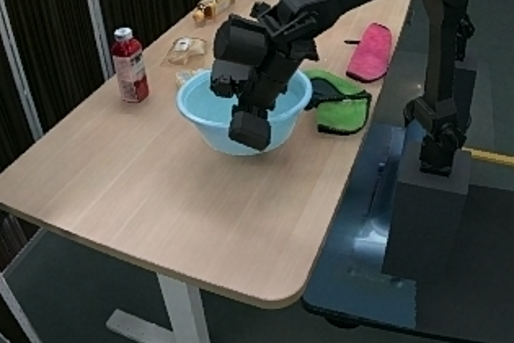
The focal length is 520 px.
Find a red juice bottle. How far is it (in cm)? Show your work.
Pixel: (134, 61)
Endpoints: (124, 40), (137, 102)
Size in the image = √((137 - 124)² + (102 - 40)²) = 63 px
True size ≈ 15.9 cm
Distance = focal length × true size / size in the image = 520 × 15.9 / 63 = 131.2 cm
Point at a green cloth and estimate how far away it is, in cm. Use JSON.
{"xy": [346, 98], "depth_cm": 116.0}
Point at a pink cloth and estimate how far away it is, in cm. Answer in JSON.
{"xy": [361, 71], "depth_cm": 126.9}
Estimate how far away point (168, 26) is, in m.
2.212
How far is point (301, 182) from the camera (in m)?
0.972
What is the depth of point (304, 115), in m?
1.161
